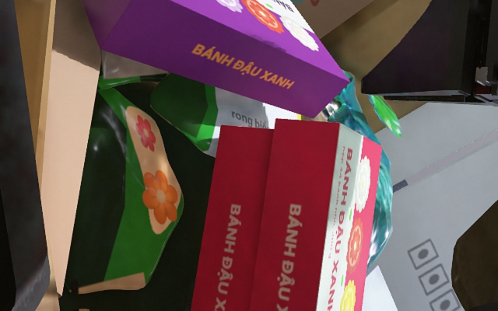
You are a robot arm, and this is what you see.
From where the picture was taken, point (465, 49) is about 32.3 centimeters away.
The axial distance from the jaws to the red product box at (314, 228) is 23.3 centimeters.
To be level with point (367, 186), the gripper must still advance 32.1 centimeters.
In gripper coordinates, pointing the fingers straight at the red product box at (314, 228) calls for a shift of 4.7 centimeters right and 11.4 centimeters down.
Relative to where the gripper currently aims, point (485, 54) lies 15.4 centimeters right and 0.7 centimeters up.
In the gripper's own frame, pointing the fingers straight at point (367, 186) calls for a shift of 10.4 centimeters right and 11.6 centimeters down.
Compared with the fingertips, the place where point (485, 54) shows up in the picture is higher.
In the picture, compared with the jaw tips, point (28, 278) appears lower.
